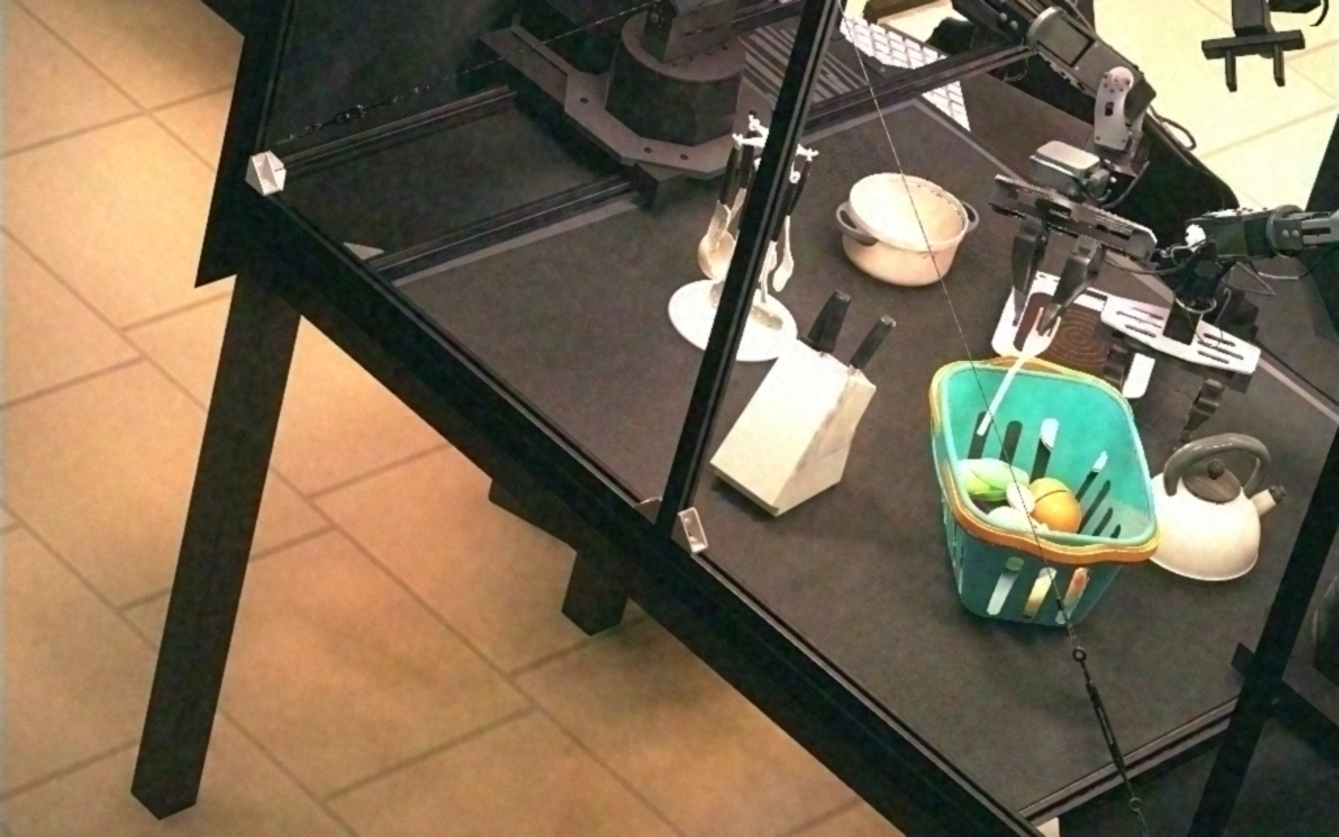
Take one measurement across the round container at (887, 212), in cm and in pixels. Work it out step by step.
Physical size ≈ 11.6 cm
Edge pixels: (850, 197), (952, 260)
Size in pixels = √((952 - 850)² + (260 - 197)²) = 120 px
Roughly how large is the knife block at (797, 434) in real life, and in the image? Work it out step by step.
Physical size ≈ 14.6 cm
Edge pixels: (754, 501), (844, 365)
Size in pixels = √((844 - 754)² + (501 - 365)²) = 163 px
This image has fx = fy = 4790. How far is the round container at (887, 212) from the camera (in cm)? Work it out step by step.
Depth = focal length × physical size / size in pixels = 4790 × 11.6 / 120 = 463.0 cm
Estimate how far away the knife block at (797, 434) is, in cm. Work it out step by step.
Depth = focal length × physical size / size in pixels = 4790 × 14.6 / 163 = 429.0 cm
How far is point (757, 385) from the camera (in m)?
4.43
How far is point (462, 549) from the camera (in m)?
5.38
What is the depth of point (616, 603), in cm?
530.2
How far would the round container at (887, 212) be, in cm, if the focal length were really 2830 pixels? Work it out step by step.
Depth = focal length × physical size / size in pixels = 2830 × 11.6 / 120 = 273.6 cm
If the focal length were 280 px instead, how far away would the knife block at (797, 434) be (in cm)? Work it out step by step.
Depth = focal length × physical size / size in pixels = 280 × 14.6 / 163 = 25.1 cm
